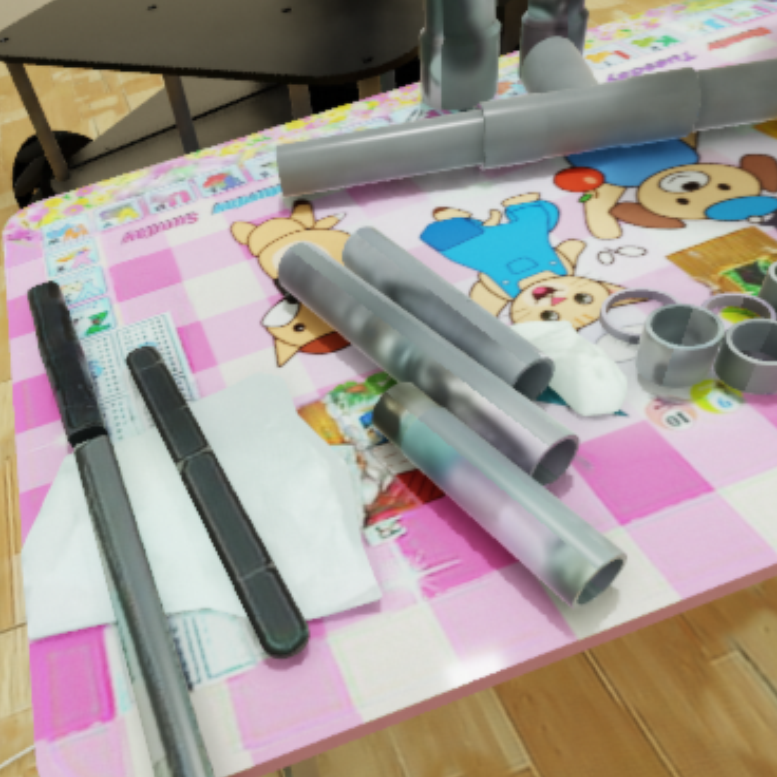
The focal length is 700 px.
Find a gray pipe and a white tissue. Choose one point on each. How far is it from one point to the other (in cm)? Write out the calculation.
Gray pipe: at (478, 471), depth ≈ 26.0 cm
White tissue: at (315, 564), depth ≈ 27.1 cm
Gap in the image plane ≈ 7.0 cm
Depth gap = 27.1 - 26.0 = 1.1 cm
Straight-line distance = √(gap in the image plane² + depth gap²) = √(7.0² + 1.1²) = 7.1 cm
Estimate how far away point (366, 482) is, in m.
0.298
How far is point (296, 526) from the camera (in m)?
0.282
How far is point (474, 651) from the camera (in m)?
0.243
